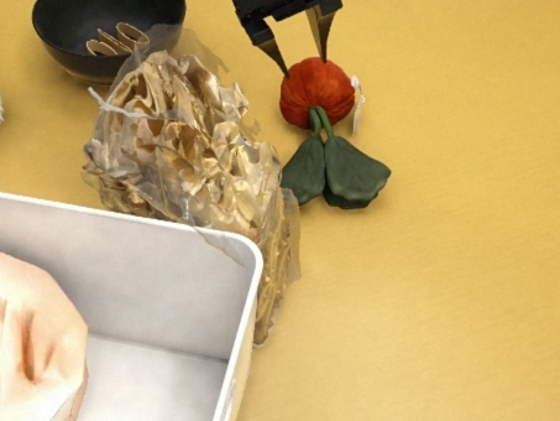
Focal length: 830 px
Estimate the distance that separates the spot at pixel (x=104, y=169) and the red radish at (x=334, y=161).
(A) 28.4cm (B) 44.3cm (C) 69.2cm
A
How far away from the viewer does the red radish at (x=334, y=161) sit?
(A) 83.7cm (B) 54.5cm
A
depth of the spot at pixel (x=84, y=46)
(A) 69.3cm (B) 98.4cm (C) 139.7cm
B
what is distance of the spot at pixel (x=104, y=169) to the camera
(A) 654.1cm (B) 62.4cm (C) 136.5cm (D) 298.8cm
B
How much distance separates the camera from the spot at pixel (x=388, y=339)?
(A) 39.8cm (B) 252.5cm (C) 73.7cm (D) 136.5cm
C
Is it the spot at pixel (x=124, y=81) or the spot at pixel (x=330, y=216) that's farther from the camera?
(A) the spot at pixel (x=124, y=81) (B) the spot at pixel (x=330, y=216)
B
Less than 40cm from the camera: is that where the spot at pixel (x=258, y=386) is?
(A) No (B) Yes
A
